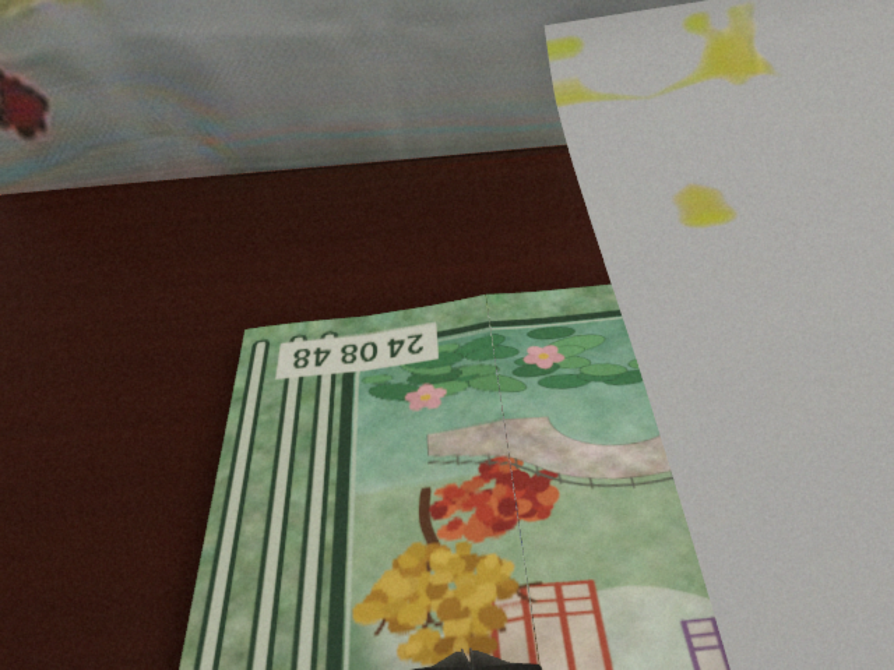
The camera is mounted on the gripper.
Q1. For this frame, decide whether the end effector is aligned with the spot at pixel 492,549 to within 3.1 centimetres.
(A) Yes (B) No
A1. A

Q2. image from the wrist: is it up or down to get on the spot at pixel 173,71
(A) down (B) up
A2. B

Q3. Compute the lateral displacement of the spot at pixel 173,71 from the center of the fingertips.
(A) left 11 centimetres (B) right 11 centimetres
A3. A

Q4. For the TCP to reach the spot at pixel 407,60, what translation is needed in the TCP frame?
(A) left 1 centimetre; down 19 centimetres; forward 21 centimetres (B) left 1 centimetre; up 19 centimetres; forward 21 centimetres
A4. B

Q5. how far till the fingertips are even with the spot at pixel 492,549
Round it.
A5. 2 centimetres

Q6. How much reach is still needed along the approach axis to get level with the spot at pixel 173,71?
(A) 14 centimetres (B) 10 centimetres (C) 21 centimetres
A6. C

